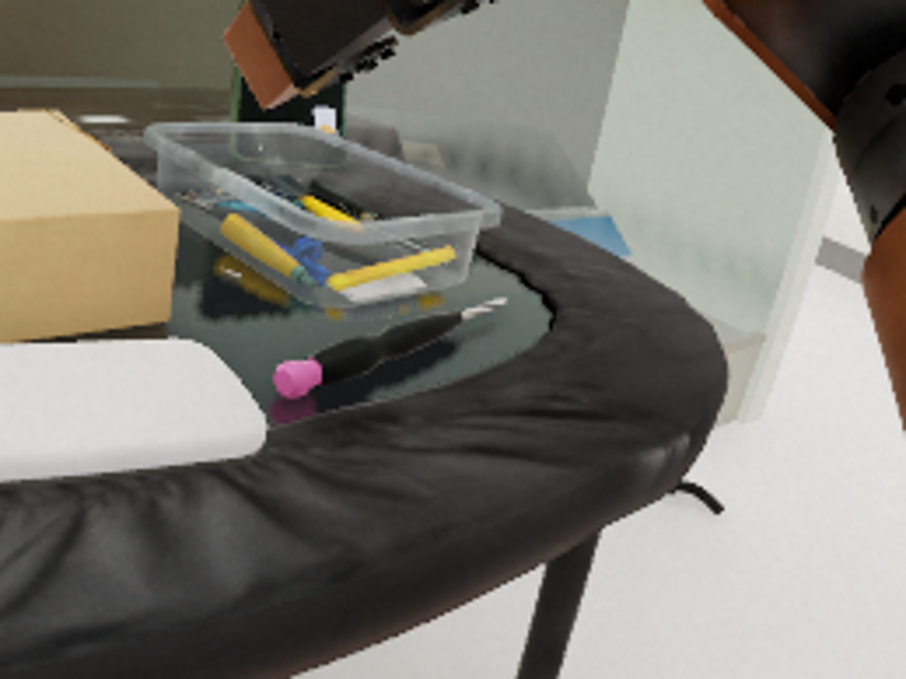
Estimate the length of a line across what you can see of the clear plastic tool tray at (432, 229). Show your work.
Physical span: about 16.0 cm
Edge pixels: (158, 152), (465, 277)
Span in the image = sqrt((465 - 158)^2 + (277 - 152)^2) = 331 px
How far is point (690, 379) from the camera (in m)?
0.333
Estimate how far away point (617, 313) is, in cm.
39.6
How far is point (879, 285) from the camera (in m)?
0.129
